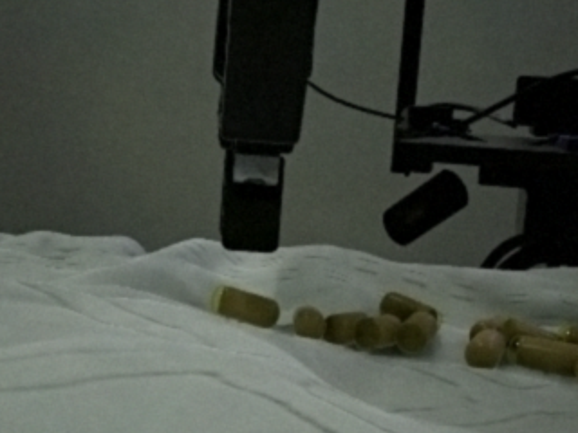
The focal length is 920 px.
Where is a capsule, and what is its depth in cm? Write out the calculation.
Position in the image: (226, 296)
Edge pixels: (211, 296), (278, 317)
Size in pixels = sqrt((278 - 211)**2 + (317 - 296)**2) = 70 px
Physical size ~ 2.8 cm
Depth = focal length * physical size / size in pixels = 920 * 2.8 / 70 = 36.8 cm
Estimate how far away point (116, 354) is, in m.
0.198
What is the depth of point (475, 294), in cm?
44.5
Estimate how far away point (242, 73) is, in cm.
29.9
